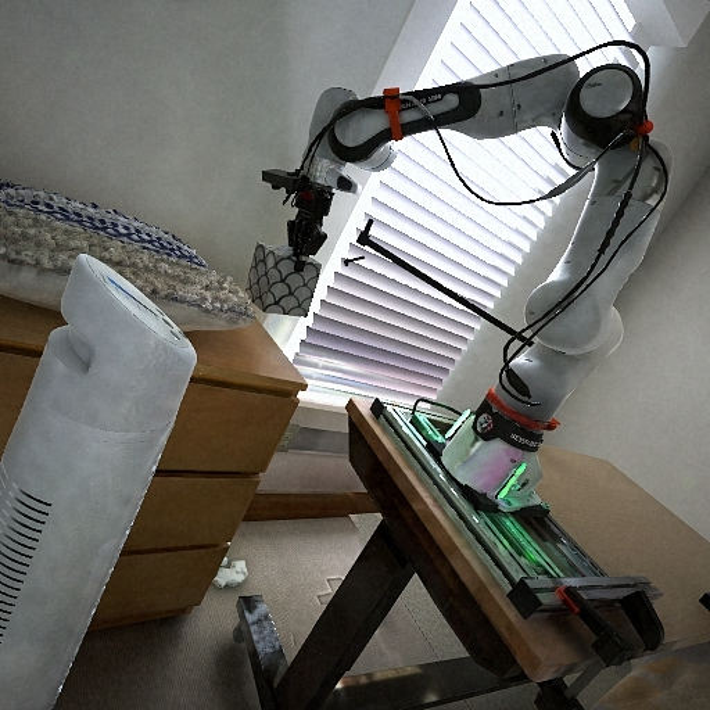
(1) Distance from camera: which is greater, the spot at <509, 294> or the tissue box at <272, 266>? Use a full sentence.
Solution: Between the spot at <509, 294> and the tissue box at <272, 266>, the one lying at greater depth is the spot at <509, 294>.
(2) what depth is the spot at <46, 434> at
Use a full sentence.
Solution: Seen from the camera, the spot at <46, 434> lies at a depth of 39.8 cm.
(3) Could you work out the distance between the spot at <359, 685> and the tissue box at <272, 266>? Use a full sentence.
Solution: The spot at <359, 685> and the tissue box at <272, 266> sit about 105.0 cm from each other.
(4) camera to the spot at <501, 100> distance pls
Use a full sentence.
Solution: The camera is separated from the spot at <501, 100> by 76.8 cm.
